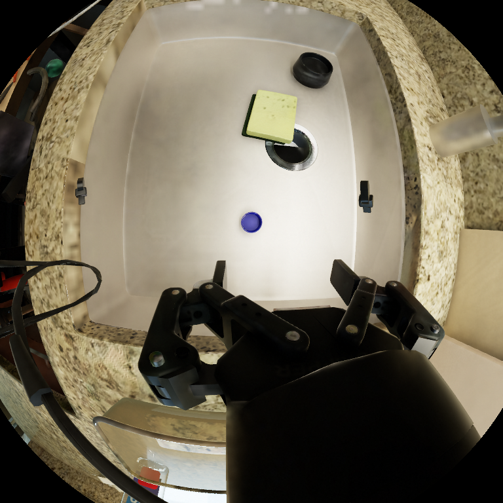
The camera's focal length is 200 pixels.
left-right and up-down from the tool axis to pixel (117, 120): Left by 8.5 in / up by 6.8 in.
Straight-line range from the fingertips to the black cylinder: 12.8 in.
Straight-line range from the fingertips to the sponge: 9.3 in.
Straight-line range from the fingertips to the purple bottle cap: 5.4 in.
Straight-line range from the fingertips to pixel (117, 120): 12.0 in.
